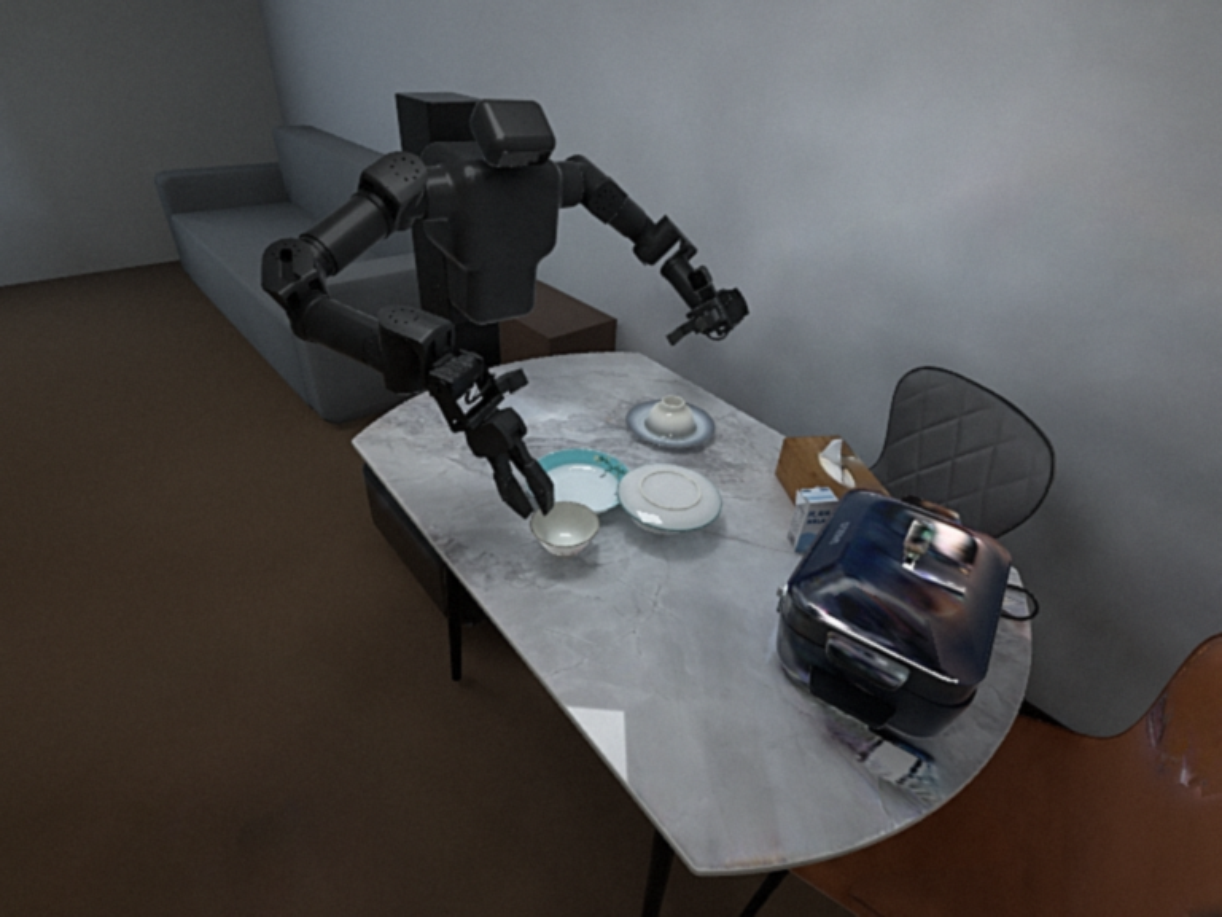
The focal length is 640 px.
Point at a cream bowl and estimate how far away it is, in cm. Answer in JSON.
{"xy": [578, 529], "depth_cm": 109.8}
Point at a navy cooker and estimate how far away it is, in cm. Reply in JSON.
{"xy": [856, 565], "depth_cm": 83.2}
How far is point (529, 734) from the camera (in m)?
1.61
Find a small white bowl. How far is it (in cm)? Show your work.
Location: (675, 419)
Edge pixels: (646, 417), (693, 417)
Apparent size = 693 - 646 = 47 px
Real size ≈ 10.4 cm
Depth = focal length * real size / apparent size = 640 * 10.4 / 47 = 141.6 cm
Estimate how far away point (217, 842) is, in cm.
136.7
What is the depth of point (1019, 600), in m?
1.05
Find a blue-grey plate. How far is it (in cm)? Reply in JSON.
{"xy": [704, 435], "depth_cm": 139.3}
